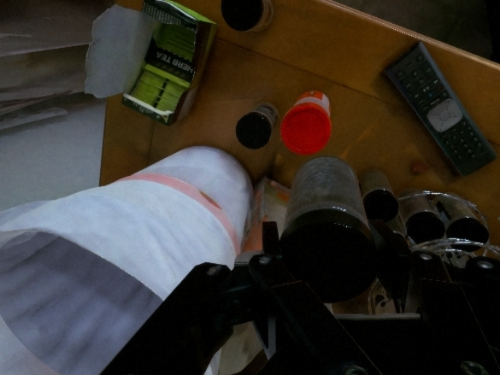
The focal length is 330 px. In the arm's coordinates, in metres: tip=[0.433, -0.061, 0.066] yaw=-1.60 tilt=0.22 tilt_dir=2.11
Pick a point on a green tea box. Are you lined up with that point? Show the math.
Green tea box: at (116, 43)
Spot straight below the gripper: (320, 230)
Error right in the image ≈ -0.228 m
Error up in the image ≈ 0.083 m
Image right, in the arm's axes = (cos(yaw), sin(yaw)) = (cos(-1.60), sin(-1.60)) = (-0.029, -1.000)
Image up, in the arm's axes = (-sin(yaw), cos(yaw)) = (1.000, -0.029)
Move = error right * image right + error up * image up = -0.228 * (-0.029, -1.000) + 0.083 * (1.000, -0.029) = (0.090, 0.226) m
Goal = tip + move = (0.433, -0.061) + (0.090, 0.226) = (0.523, 0.165) m
Length of the move = sqrt(0.090^2 + 0.226^2) = 0.243 m
Lined up (within 0.02 m)? 0.243 >= 0.02, so no
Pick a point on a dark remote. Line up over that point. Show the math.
Dark remote: at (432, 96)
Spot straight below the gripper: (320, 230)
Error right in the image ≈ 0.131 m
Error up in the image ≈ 0.022 m
Image right, in the arm's axes = (cos(yaw), sin(yaw)) = (cos(-1.60), sin(-1.60)) = (-0.029, -1.000)
Image up, in the arm's axes = (-sin(yaw), cos(yaw)) = (1.000, -0.029)
Move = error right * image right + error up * image up = 0.131 * (-0.029, -1.000) + 0.022 * (1.000, -0.029) = (0.018, -0.132) m
Goal = tip + move = (0.433, -0.061) + (0.018, -0.132) = (0.451, -0.193) m
Length of the move = sqrt(0.018^2 + (-0.132)^2) = 0.133 m
Already lined up (within 0.02 m)? 0.133 >= 0.02, so no
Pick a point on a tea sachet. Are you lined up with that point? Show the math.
Tea sachet: at (168, 97)
Spot straight below the gripper: (320, 230)
Error right in the image ≈ -0.212 m
Error up in the image ≈ 0.016 m
Image right, in the arm's axes = (cos(yaw), sin(yaw)) = (cos(-1.60), sin(-1.60)) = (-0.029, -1.000)
Image up, in the arm's axes = (-sin(yaw), cos(yaw)) = (1.000, -0.029)
Move = error right * image right + error up * image up = -0.212 * (-0.029, -1.000) + 0.016 * (1.000, -0.029) = (0.022, 0.212) m
Goal = tip + move = (0.433, -0.061) + (0.022, 0.212) = (0.455, 0.151) m
Length of the move = sqrt(0.022^2 + 0.212^2) = 0.213 m
Lined up (within 0.02 m)? 0.213 >= 0.02, so no
